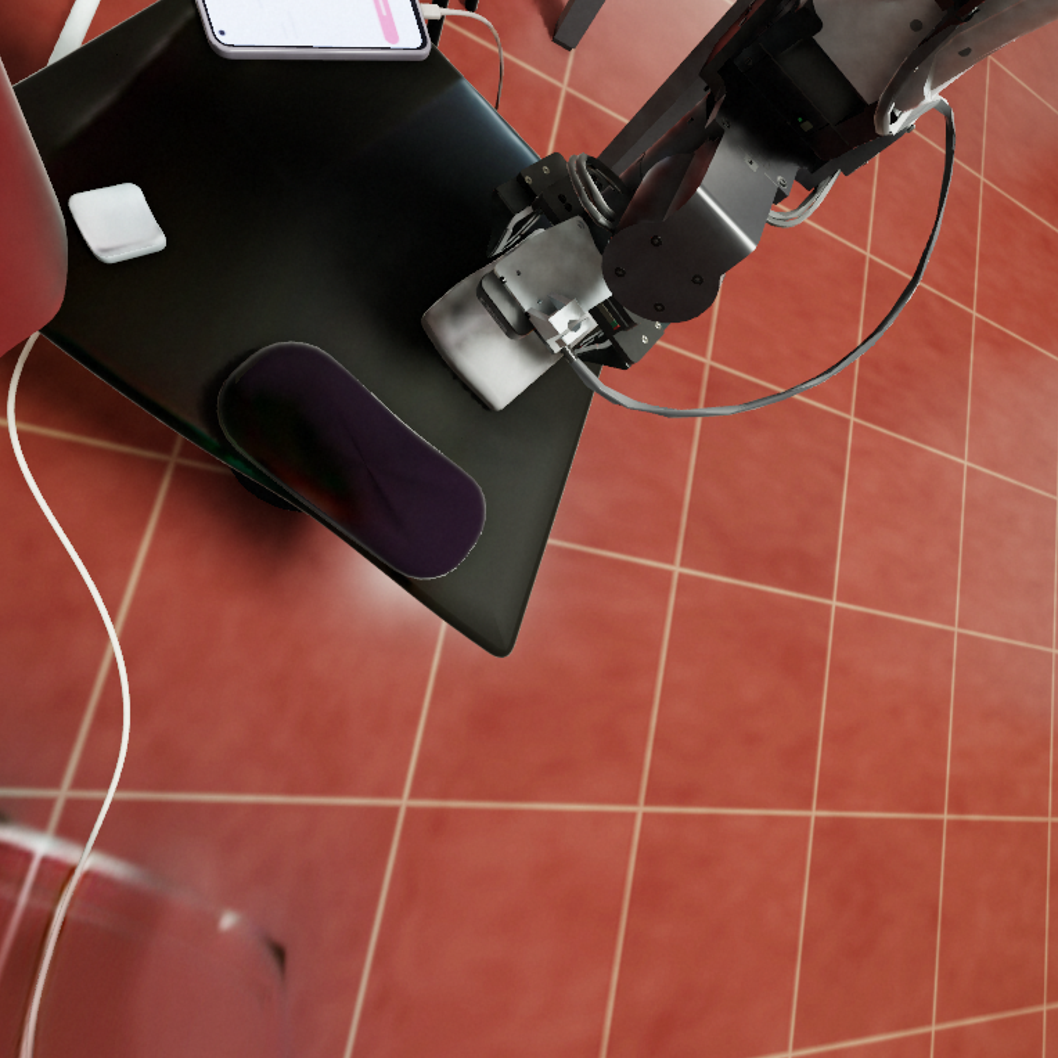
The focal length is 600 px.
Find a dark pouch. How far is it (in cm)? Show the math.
Pixel: (273, 414)
Edge pixels: (240, 365), (465, 558)
Span in the image = sqrt((465 - 240)**2 + (558 - 365)**2) = 296 px
Physical span ~ 19.2 cm
Distance from the camera = focal length * physical span / span in the image = 600 * 19.2 / 296 = 38.9 cm
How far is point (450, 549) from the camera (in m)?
0.42
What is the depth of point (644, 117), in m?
0.57
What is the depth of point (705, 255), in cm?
26.0
